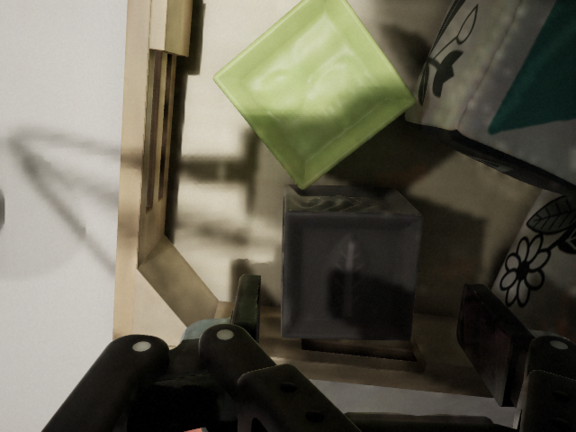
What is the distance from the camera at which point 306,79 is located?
0.18 metres

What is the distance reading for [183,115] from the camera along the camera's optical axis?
23.3 cm

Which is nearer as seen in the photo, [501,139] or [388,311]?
[501,139]

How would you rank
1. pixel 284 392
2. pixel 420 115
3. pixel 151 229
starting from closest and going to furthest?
pixel 284 392
pixel 420 115
pixel 151 229

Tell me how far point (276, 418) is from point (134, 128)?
133 millimetres

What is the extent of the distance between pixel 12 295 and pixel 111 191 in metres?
0.08

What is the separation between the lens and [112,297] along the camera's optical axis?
0.26 m

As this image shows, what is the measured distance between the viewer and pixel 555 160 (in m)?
0.16

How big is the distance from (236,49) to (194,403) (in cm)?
16.2

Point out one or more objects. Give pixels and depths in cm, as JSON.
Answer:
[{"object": "gray cube", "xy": [351, 244], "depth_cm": 19.7}, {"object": "light green cube", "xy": [307, 92], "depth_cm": 18.3}]

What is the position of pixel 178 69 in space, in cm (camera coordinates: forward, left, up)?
(22.7, 5.0, 6.7)

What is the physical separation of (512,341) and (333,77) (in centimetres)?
10.6

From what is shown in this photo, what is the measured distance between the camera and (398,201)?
21.9cm

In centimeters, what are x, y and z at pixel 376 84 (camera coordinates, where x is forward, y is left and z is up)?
(18.2, -3.2, 4.8)

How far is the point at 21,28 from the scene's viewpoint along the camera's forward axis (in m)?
0.23

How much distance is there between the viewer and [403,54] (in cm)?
22.7

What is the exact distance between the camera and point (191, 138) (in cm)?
23.5

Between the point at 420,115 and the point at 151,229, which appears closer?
the point at 420,115
